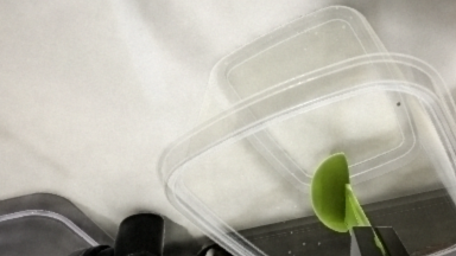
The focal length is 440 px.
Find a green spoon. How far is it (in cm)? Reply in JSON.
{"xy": [328, 197], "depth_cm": 21.7}
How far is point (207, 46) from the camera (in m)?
0.200
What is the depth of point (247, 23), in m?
0.193
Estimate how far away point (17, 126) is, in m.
0.228
